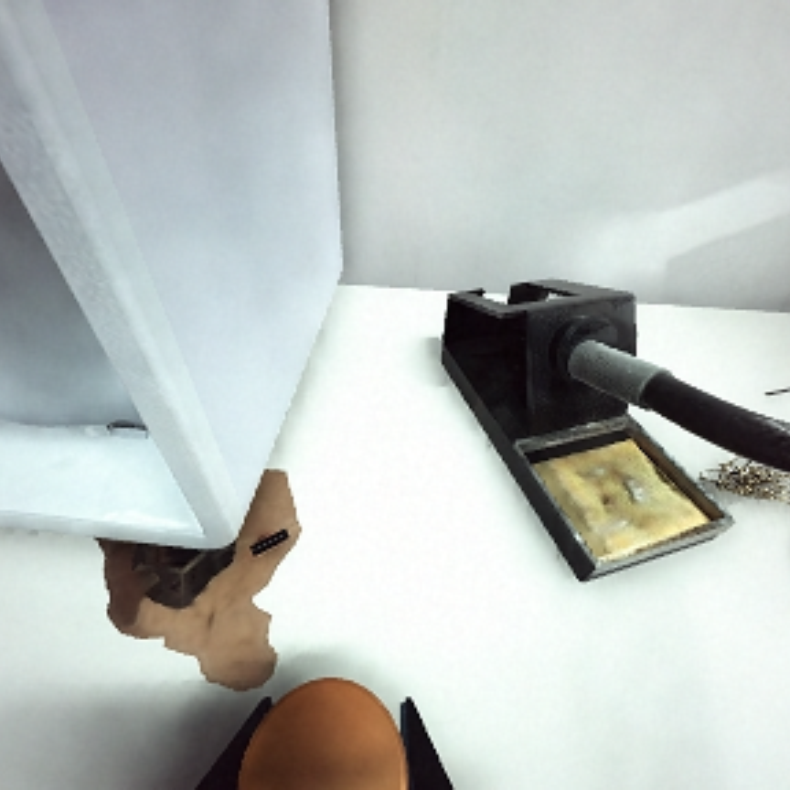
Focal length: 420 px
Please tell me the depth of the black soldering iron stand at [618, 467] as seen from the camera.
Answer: Approx. 20.2 centimetres
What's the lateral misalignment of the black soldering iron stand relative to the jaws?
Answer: Right: 12.5 centimetres
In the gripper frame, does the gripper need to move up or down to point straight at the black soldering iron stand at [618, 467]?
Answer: Up
